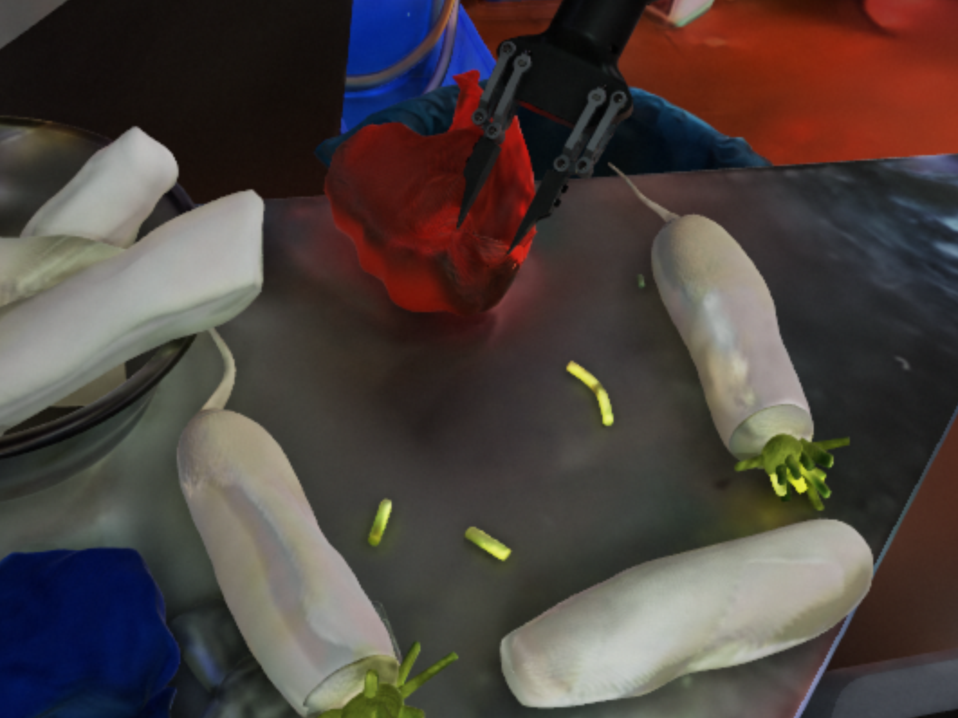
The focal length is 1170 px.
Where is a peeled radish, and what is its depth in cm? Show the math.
Location: (165, 266)
Opposite edges: (50, 286), (96, 378)
Apparent span = √((96 - 50)² + (378 - 286)²) = 103 px
True span ≈ 6.1 cm
Distance = focal length · true span / apparent span = 1170 · 6.1 / 103 = 69.3 cm
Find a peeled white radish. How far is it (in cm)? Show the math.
Location: (661, 628)
Opposite edges: (503, 671), (873, 557)
Apparent span = √((873 - 503)² + (671 - 557)²) = 387 px
True span ≈ 23.2 cm
Distance = focal length · true span / apparent span = 1170 · 23.2 / 387 = 70.1 cm
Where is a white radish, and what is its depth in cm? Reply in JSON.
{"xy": [352, 679], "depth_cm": 57.4}
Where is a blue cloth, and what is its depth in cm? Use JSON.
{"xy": [2, 650], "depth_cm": 64.8}
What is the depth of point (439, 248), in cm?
83.7
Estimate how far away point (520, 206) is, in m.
0.869
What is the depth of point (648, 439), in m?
0.816
